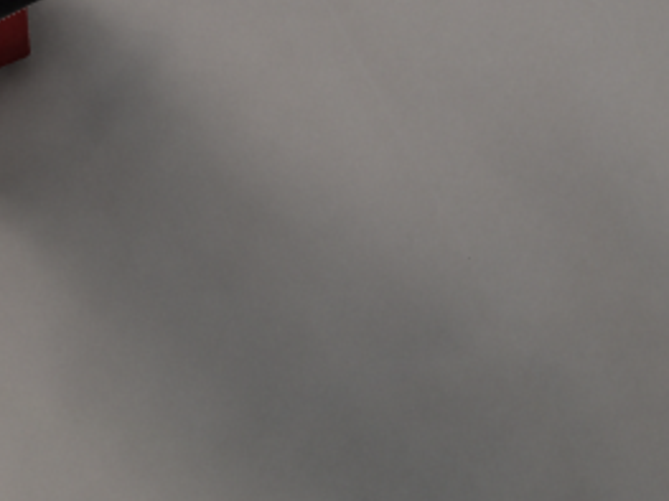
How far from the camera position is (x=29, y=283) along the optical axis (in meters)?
0.466

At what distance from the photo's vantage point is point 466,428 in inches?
17.98

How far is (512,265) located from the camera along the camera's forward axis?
482 mm

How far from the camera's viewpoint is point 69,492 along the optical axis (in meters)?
0.438

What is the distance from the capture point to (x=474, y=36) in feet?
1.704

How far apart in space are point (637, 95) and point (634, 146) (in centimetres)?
1.7

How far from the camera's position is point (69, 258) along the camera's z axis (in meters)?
0.471

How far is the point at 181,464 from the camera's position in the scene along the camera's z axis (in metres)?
0.445

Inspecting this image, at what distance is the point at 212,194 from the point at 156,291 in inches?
1.23

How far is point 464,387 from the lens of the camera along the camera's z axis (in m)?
0.462

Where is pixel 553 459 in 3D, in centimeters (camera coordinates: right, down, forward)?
(5.1, 4.9, 45.5)

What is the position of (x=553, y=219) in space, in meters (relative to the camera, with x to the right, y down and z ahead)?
(0.055, -0.008, 0.491)

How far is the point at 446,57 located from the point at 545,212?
5.3cm

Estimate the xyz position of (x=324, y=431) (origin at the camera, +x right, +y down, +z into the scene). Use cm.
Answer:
(-0.2, 4.2, 45.3)

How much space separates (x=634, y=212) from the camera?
1.622ft

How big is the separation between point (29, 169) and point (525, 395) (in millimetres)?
134
